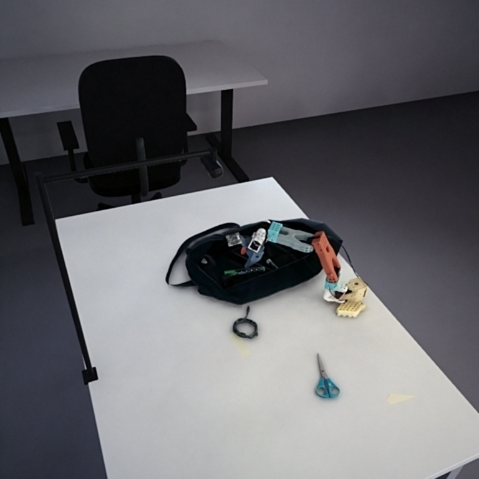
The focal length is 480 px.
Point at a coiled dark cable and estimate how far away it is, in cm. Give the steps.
Position in the image: (236, 332)
Edge pixels: (232, 329), (253, 321)
Size in pixels = √((253 − 232)² + (329 − 321)²) = 22 px
True size ≈ 6.5 cm
Depth = focal length × true size / size in pixels = 480 × 6.5 / 22 = 141.8 cm
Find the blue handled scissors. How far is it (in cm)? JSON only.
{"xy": [328, 381], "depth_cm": 120.1}
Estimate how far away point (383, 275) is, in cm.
263.7
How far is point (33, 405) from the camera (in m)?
1.955
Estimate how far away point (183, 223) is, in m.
1.701
